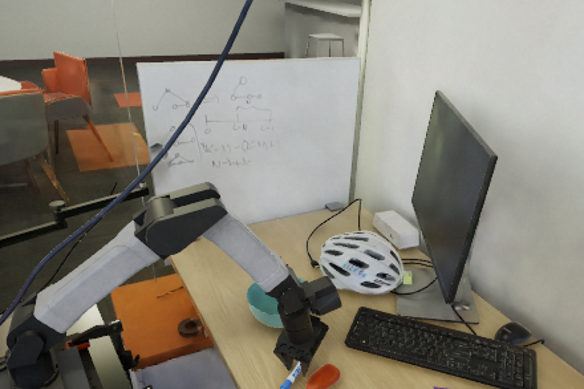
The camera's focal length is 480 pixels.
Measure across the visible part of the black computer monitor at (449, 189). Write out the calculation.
Real size ≈ 54.7 cm
Endpoints: (436, 321), (458, 110)
Size in the image = √((458 − 436)² + (321 − 110)²) = 212 px
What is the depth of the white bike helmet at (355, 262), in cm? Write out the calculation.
Real size ≈ 24.2 cm
Endpoints: (318, 262), (402, 262)
Size in the image = 402 − 318 = 84 px
Depth = focal length × real size ÷ size in the image = 480 × 24.2 ÷ 84 = 138.3 cm
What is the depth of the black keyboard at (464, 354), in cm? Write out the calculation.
Real size ≈ 44.8 cm
Endpoints: (352, 324), (537, 374)
Size in the image = √((537 − 352)² + (374 − 324)²) = 192 px
Depth = focal length × real size ÷ size in the image = 480 × 44.8 ÷ 192 = 112.0 cm
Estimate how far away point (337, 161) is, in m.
1.778
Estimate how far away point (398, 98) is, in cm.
163.9
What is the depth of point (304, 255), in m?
1.515
